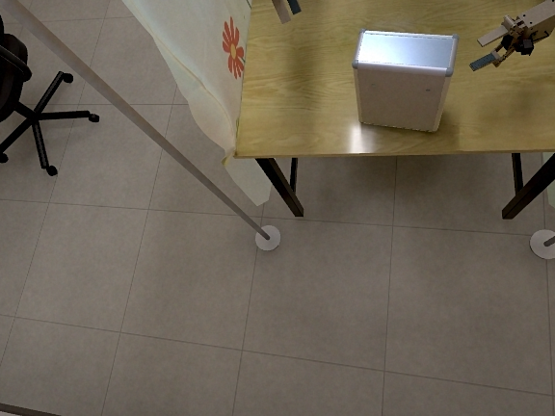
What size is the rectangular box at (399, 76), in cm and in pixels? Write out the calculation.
Physical size ≈ 20.8 cm
Edge pixels: (353, 71), (449, 83)
Size in the image = √((449 - 353)² + (83 - 71)²) = 97 px
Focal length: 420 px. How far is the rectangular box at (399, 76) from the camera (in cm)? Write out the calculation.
Distance from the camera = focal length × physical size / size in the image = 420 × 20.8 / 97 = 90.1 cm
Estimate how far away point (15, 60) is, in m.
1.83
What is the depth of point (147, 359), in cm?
187.4
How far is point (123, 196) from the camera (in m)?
2.16
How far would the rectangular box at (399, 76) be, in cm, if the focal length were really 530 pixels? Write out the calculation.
Distance from the camera = focal length × physical size / size in the image = 530 × 20.8 / 97 = 113.6 cm
